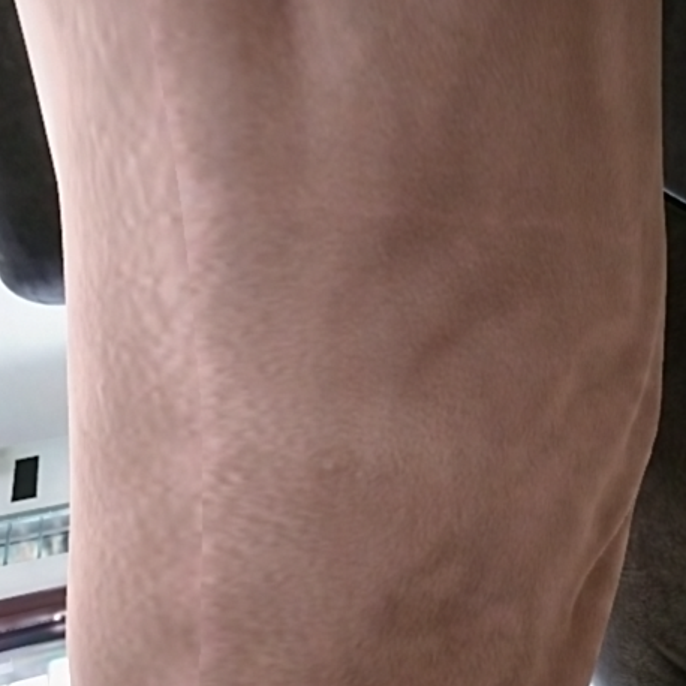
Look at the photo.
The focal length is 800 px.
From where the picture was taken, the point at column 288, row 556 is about 12.0cm away.
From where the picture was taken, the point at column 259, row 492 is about 12.1cm away.
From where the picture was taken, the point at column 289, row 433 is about 12.2cm away.
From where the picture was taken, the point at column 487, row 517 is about 13.4cm away.
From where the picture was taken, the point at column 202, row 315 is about 12.1cm away.
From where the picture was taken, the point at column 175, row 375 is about 12.3cm away.
